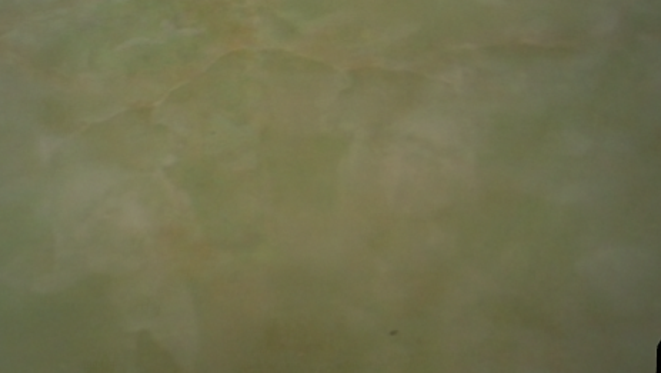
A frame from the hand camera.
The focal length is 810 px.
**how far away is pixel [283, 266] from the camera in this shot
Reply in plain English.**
The distance between the lens and pixel [283, 266] is 18.2 cm.

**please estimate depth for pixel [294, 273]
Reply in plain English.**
The estimated depth of pixel [294, 273] from the camera is 18.0 cm.

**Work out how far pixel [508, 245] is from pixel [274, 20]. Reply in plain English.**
The segment joining pixel [508, 245] and pixel [274, 20] has a length of 9.3 cm.

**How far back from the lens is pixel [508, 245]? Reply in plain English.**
Pixel [508, 245] is at a depth of 18.4 cm.

